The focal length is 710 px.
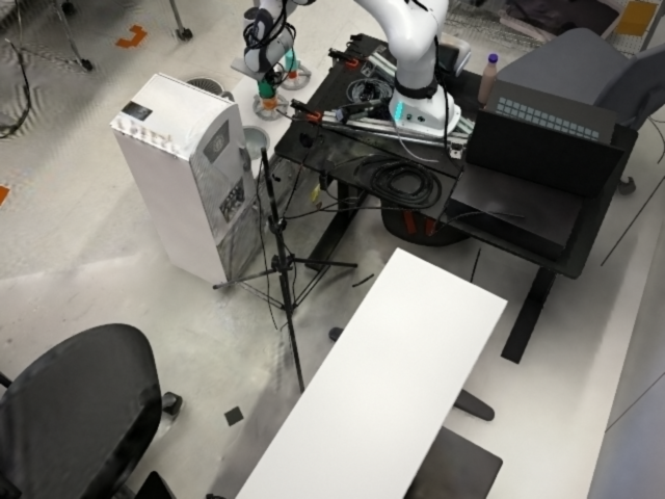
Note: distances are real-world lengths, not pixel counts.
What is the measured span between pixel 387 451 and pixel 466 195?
756 millimetres

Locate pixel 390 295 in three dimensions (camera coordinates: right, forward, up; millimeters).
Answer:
(151, 1867, -121)

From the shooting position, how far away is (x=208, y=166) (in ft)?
7.14

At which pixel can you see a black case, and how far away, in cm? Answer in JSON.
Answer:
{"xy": [541, 207], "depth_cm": 199.5}

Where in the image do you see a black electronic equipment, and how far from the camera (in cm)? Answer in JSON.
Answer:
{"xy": [583, 164], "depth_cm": 188.3}

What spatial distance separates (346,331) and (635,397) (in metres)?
1.01

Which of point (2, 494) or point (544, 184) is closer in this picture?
point (2, 494)

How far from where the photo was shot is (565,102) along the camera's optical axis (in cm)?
216.0

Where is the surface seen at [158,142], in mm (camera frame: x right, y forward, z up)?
(-519, 2121, 317)

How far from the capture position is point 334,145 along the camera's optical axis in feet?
7.40

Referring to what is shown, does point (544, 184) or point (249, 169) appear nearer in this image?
point (544, 184)

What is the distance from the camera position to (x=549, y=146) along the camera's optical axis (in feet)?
6.12

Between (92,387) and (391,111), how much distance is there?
48.24 inches

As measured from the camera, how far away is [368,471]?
1.64 m

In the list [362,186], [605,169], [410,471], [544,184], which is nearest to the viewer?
[410,471]

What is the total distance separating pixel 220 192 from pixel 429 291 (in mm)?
825

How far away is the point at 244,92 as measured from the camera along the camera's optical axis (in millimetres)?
2727

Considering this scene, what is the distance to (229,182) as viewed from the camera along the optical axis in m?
2.35

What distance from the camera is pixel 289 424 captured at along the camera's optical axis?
170.1cm

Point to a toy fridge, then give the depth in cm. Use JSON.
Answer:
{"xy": [227, 194], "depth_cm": 237.3}
